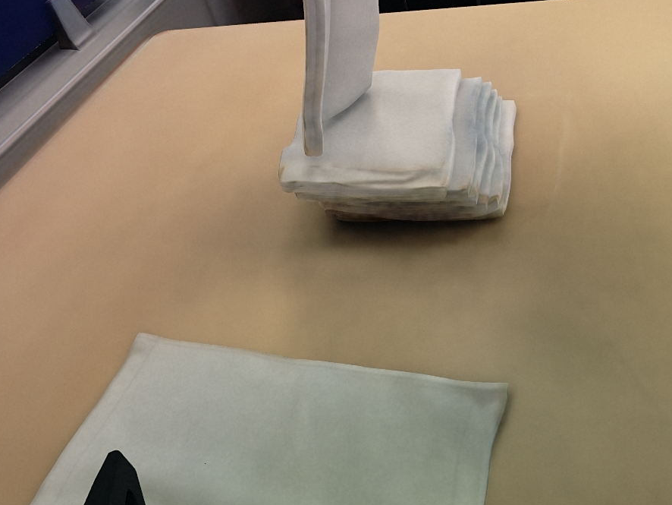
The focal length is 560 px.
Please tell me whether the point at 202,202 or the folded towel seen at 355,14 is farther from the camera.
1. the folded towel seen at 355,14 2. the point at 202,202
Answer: 2. the point at 202,202
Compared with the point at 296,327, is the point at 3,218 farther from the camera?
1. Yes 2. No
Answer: 1. Yes
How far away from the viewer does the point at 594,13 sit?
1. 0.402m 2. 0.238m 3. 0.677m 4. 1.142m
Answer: 3. 0.677m
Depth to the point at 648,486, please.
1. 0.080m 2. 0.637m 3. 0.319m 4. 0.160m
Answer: 3. 0.319m
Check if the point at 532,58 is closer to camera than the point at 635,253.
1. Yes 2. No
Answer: 2. No
